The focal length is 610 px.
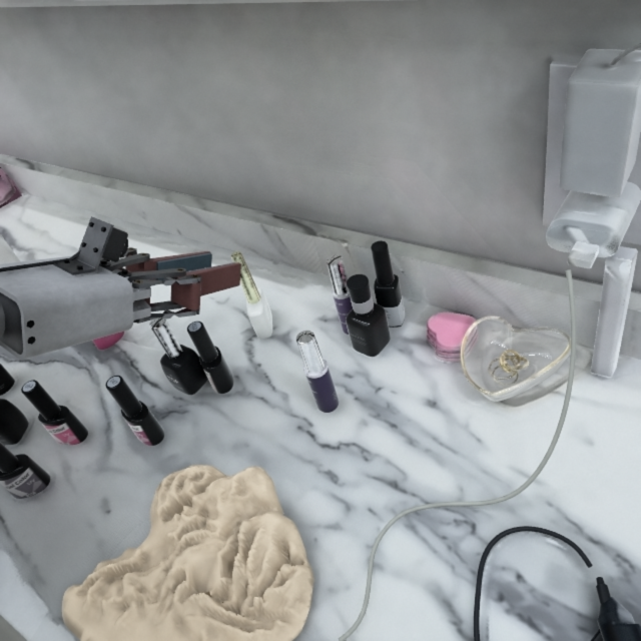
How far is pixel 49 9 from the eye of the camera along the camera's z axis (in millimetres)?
644

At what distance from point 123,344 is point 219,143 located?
238mm

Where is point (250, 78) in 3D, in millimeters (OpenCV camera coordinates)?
(-63, -220, 550)

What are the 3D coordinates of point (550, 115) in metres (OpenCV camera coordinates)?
(0.157, -0.140, 0.413)

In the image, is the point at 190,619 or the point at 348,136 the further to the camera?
the point at 348,136

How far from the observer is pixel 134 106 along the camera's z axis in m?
0.68

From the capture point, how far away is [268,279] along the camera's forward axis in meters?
0.68

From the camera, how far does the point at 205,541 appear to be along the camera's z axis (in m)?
0.42

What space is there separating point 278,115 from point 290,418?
278 mm

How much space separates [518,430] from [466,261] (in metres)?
0.16

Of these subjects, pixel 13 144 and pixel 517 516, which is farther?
pixel 13 144

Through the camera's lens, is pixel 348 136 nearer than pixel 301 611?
No

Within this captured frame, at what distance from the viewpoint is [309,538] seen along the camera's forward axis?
45.0 cm

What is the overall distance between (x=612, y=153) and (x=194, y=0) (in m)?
0.35

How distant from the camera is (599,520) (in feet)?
1.35

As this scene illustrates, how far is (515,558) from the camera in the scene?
1.337 ft

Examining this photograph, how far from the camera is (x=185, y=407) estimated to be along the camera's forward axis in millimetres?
570
